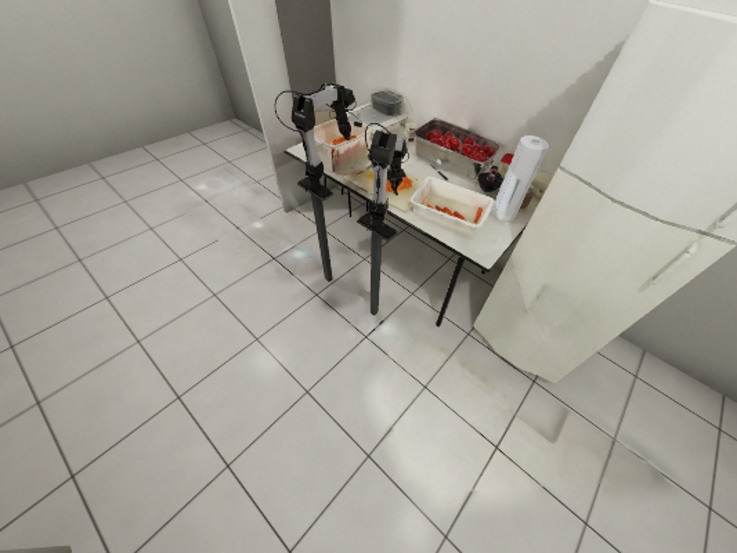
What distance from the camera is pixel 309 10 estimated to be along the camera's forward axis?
202.3 centimetres

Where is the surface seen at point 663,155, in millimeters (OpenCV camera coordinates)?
(882, -366, 828)

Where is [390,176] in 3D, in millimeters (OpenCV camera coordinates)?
(126, -528, 1577)

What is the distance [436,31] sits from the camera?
176.9 centimetres

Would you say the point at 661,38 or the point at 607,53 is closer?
the point at 661,38

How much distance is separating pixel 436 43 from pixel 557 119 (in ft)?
2.83

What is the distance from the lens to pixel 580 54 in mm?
1368

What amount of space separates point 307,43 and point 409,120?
2.798 feet

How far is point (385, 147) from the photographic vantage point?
1.29m

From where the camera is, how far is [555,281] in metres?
1.32

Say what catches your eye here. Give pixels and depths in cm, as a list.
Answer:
- tall white cylinder (504, 202): 153.2 cm
- steel tomato pan (430, 152): 190.0 cm
- fridge (575, 250): 117.8 cm
- white carrot bin (440, 188): 170.8 cm

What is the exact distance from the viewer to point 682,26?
70.0 centimetres

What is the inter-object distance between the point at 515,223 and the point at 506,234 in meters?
0.12

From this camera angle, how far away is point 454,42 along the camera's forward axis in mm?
1733

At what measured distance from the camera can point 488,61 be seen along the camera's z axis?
1662 millimetres

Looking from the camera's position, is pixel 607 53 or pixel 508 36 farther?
pixel 508 36

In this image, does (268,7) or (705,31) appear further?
(268,7)

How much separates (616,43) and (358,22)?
1.59m
